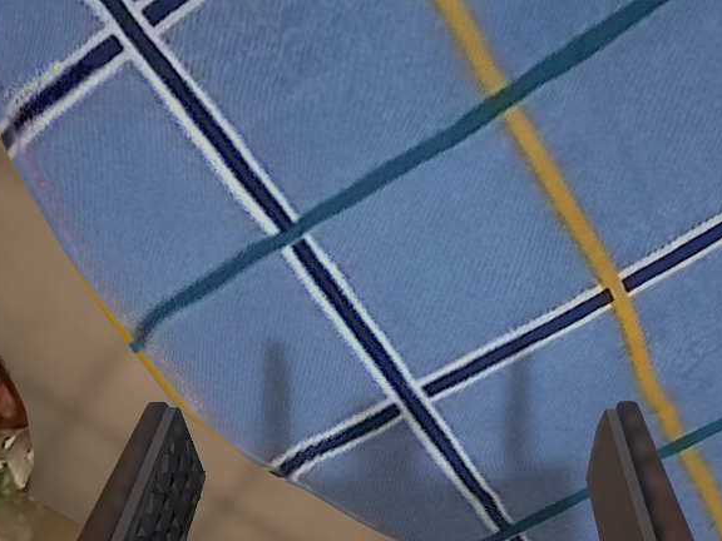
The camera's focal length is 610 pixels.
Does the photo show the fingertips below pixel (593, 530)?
No.
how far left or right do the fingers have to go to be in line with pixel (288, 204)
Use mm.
42 millimetres left to line up with pixel (288, 204).
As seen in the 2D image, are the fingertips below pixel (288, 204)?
Yes.
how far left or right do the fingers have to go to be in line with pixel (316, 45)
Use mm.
28 millimetres left to line up with pixel (316, 45).
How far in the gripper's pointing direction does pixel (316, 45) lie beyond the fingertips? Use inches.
4.7 inches from the fingertips.
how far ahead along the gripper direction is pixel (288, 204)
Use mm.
Pixel (288, 204) is 105 millimetres ahead.
